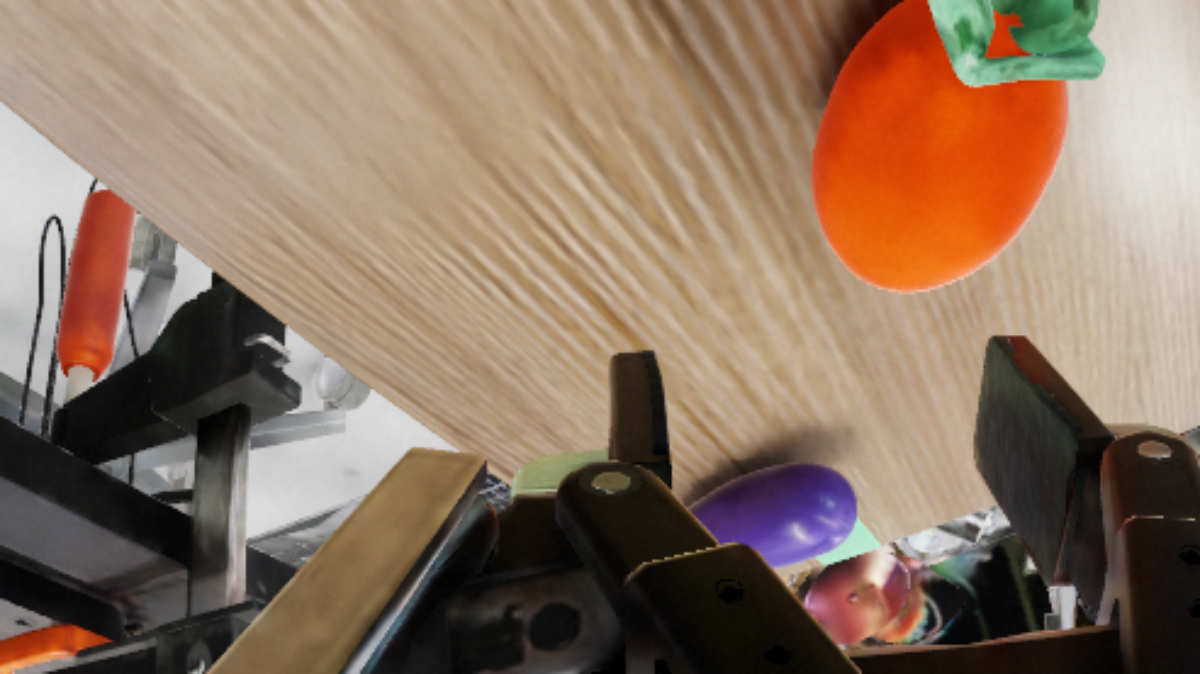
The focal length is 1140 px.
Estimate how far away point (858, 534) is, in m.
0.400
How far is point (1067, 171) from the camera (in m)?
0.246
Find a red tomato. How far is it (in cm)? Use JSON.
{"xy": [921, 217], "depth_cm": 17.9}
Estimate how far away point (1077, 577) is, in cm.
12.8
